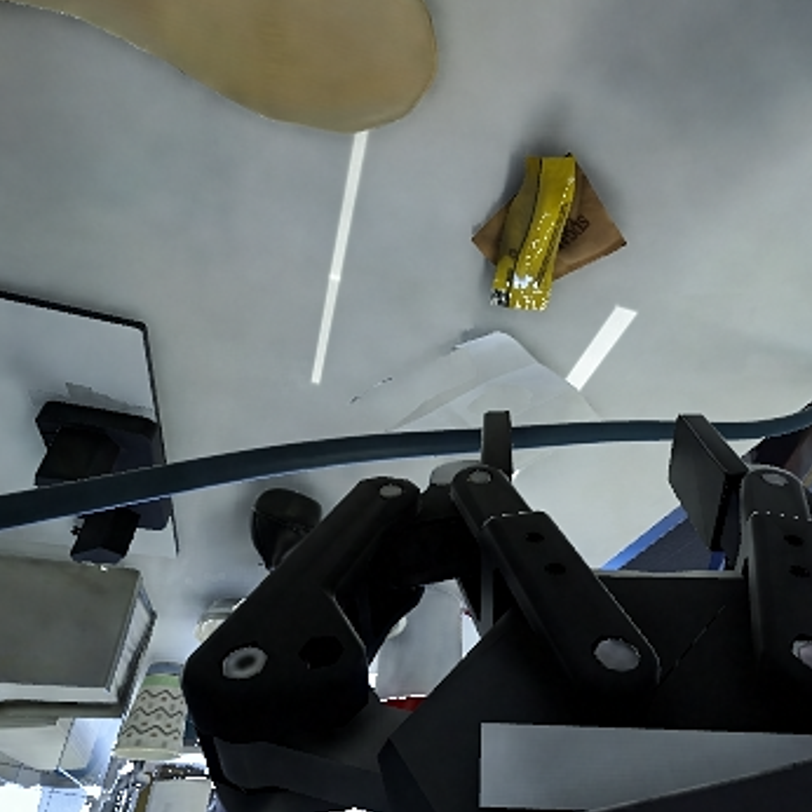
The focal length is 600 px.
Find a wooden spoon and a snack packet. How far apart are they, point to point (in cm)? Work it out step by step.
Wooden spoon: pixel (238, 5), depth ≈ 19.5 cm
Snack packet: pixel (552, 207), depth ≈ 24.0 cm
Offset across the image ≈ 11.7 cm
Depth offset = 24.0 - 19.5 = 4.5 cm
Straight-line distance = √(offset across the image² + depth offset²) = √(11.7² + 4.5²) = 12.5 cm
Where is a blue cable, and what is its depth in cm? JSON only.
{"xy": [160, 479], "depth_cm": 15.9}
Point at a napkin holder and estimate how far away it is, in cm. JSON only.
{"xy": [31, 742], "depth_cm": 58.8}
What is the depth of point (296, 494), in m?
0.449
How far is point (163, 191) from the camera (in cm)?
25.3
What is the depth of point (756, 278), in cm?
29.9
